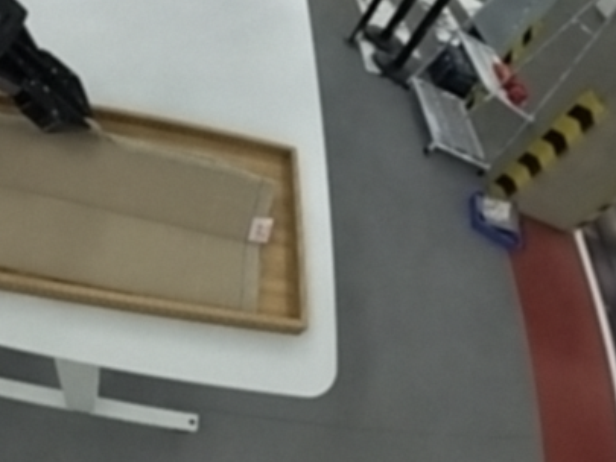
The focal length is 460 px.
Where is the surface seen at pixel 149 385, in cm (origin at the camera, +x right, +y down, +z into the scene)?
(-41.3, 41.1, 112.8)

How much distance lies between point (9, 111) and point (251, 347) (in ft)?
1.376

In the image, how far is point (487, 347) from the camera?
177.9cm

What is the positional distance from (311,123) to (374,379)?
39.86 inches

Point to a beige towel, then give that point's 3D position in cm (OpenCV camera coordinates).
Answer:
(130, 198), at (-18.7, -3.7, 46.3)

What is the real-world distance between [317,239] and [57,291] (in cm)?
32.1

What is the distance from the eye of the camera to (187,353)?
437 mm

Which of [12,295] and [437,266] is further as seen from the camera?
[437,266]

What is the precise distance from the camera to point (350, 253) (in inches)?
66.91

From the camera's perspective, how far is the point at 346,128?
83.06 inches

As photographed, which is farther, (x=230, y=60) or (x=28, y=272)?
(x=230, y=60)

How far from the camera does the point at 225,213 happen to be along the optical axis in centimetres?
50.1

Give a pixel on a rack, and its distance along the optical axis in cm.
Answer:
[482, 79], 201.4 cm

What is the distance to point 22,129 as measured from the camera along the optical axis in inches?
16.06

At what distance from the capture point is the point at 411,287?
1.748m

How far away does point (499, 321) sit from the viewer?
189.6 centimetres

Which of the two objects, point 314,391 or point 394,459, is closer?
point 314,391

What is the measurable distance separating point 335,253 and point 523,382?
101.5 cm

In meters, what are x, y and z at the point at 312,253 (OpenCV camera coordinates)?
(0.006, 0.027, 0.572)
